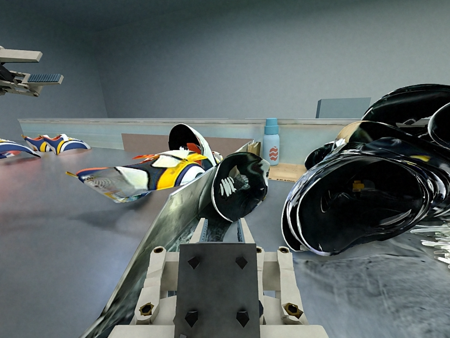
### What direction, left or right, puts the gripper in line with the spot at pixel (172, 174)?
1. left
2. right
1

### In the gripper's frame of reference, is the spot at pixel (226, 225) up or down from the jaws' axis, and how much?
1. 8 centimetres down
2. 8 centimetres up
1

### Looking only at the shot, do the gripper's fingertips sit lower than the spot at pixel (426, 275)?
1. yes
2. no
2

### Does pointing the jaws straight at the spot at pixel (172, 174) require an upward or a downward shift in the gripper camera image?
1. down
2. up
2

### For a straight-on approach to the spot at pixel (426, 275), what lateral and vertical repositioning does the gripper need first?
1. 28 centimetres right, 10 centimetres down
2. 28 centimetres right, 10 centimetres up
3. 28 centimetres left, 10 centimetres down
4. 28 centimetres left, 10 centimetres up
1

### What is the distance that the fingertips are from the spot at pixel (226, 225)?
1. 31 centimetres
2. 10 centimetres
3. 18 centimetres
3

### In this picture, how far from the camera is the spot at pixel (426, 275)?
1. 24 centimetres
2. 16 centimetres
1

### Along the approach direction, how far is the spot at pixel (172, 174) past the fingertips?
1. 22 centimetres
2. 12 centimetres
2

